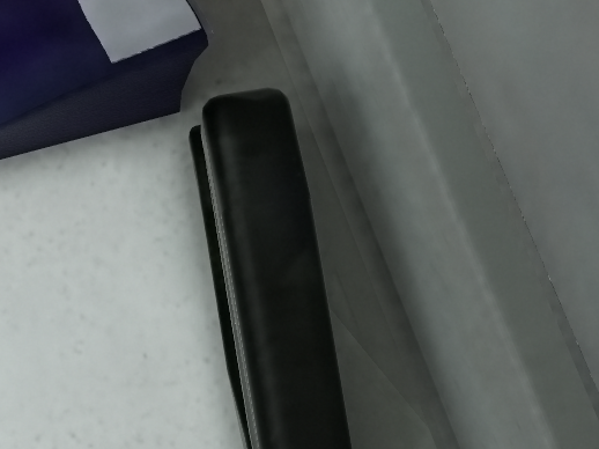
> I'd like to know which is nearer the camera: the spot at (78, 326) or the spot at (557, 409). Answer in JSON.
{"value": "spot at (557, 409)"}
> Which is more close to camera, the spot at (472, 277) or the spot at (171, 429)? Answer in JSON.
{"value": "spot at (472, 277)"}
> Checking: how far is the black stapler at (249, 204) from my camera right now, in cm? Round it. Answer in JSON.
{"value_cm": 32}
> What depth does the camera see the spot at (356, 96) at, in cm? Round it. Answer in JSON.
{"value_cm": 34}
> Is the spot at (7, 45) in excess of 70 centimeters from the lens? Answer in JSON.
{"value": false}
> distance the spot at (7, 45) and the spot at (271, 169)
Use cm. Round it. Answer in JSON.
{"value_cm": 9}
